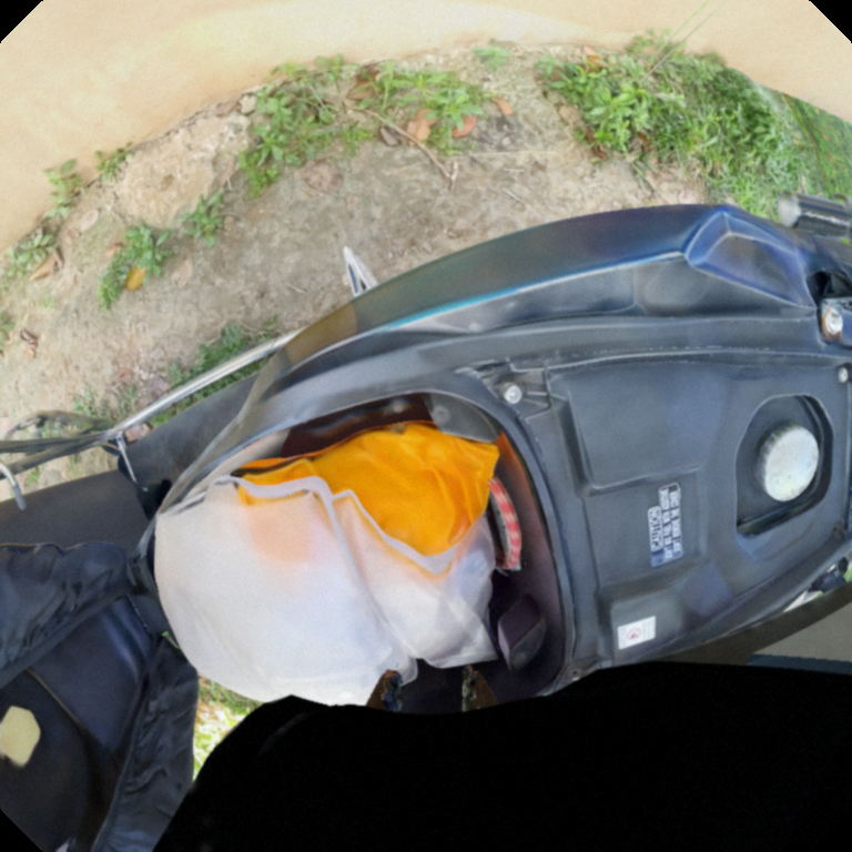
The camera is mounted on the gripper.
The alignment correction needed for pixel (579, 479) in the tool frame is 10.3 cm right and 1.2 cm down.
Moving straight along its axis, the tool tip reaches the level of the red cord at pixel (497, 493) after 19.8 cm.
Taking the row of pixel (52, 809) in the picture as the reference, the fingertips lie above it.
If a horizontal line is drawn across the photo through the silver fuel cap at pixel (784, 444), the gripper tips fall below it.
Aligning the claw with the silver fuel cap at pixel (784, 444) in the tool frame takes 26.6 cm right and 2.3 cm up.
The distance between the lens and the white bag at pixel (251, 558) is 24.9 cm.
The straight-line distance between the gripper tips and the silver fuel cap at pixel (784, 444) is 29.4 cm.
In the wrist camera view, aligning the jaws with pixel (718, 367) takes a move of 19.3 cm right and 7.2 cm up.
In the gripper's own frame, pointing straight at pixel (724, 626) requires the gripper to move down.
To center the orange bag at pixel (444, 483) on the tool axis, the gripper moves 1.2 cm right and 3.1 cm down.
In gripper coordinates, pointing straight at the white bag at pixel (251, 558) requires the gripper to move down.
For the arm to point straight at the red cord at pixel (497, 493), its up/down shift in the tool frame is 4.2 cm down.
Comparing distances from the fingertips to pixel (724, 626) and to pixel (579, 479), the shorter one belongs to pixel (579, 479).
